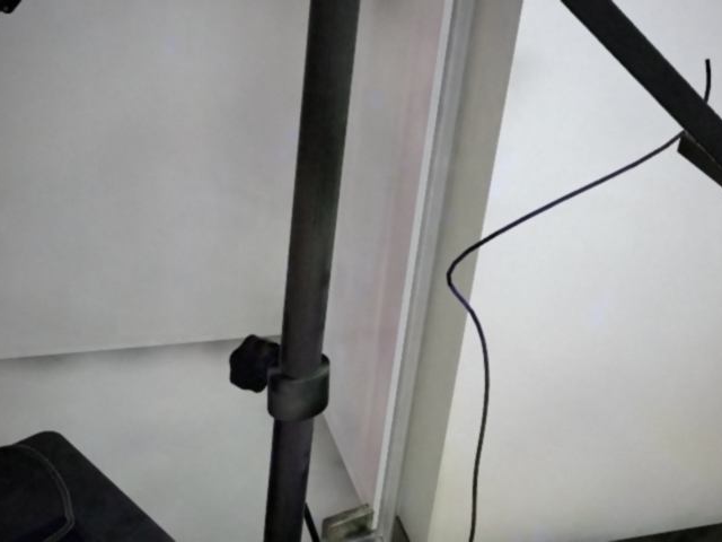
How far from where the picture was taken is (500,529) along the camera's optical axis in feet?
6.249

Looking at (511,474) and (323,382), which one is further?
(511,474)

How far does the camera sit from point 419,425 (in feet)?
6.120

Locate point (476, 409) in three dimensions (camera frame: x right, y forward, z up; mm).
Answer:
(181, 1741, -217)

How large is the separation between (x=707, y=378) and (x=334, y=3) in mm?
1431

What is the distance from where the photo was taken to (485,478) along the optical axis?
1828 millimetres

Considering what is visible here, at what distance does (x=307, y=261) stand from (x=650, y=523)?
4.972ft

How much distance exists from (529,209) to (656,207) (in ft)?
0.679

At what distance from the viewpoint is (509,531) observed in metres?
1.915

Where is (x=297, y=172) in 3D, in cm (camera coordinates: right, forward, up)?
(-3.8, 66.5, 5.9)

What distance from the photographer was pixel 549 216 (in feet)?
5.205

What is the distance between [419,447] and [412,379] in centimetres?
11.4

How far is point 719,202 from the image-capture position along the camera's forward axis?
166.8 centimetres

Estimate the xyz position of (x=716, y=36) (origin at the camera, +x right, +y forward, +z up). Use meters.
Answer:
(0.484, 1.512, 0.318)

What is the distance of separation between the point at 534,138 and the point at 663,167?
0.224m

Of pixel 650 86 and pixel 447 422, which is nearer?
pixel 650 86

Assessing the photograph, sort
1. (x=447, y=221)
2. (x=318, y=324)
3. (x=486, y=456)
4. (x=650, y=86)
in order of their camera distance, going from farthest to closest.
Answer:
1. (x=486, y=456)
2. (x=447, y=221)
3. (x=318, y=324)
4. (x=650, y=86)

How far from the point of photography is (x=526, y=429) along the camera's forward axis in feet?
5.897

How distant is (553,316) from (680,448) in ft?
1.426

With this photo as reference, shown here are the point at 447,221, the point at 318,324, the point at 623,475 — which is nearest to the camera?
the point at 318,324

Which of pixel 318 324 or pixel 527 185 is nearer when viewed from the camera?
pixel 318 324

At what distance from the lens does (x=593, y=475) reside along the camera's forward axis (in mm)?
1905

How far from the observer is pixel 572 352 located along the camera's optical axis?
1739 mm
